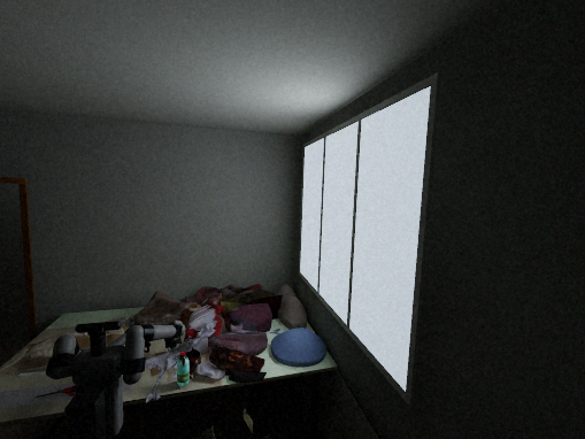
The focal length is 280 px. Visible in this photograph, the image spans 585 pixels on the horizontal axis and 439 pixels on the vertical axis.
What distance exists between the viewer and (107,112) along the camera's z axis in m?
2.33

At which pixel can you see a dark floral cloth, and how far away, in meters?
(226, 361), 1.859 meters

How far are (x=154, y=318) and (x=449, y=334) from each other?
7.339 feet

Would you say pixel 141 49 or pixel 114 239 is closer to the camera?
pixel 141 49

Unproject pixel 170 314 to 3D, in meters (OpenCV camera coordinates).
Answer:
(-1.037, 0.809, 2.412)

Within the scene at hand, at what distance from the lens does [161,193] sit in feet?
9.10

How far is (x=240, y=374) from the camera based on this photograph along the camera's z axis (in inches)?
70.88

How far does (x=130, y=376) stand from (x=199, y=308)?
46.20 inches

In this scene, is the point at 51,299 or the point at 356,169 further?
the point at 51,299

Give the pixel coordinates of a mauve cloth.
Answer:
(254,322)

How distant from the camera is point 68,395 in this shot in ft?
5.37

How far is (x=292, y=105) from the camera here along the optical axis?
1905 mm

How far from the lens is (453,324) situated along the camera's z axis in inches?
38.14

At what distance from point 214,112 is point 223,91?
52.5 centimetres

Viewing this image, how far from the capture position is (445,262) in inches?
39.60

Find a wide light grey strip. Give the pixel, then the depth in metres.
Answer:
(16, 394), 1.643 metres

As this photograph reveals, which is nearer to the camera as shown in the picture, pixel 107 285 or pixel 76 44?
pixel 76 44

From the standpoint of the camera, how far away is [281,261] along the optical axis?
3141 mm

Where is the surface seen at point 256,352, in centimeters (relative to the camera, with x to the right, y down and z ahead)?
(-25.6, 96.6, 203.5)

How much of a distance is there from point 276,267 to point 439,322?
2234 mm
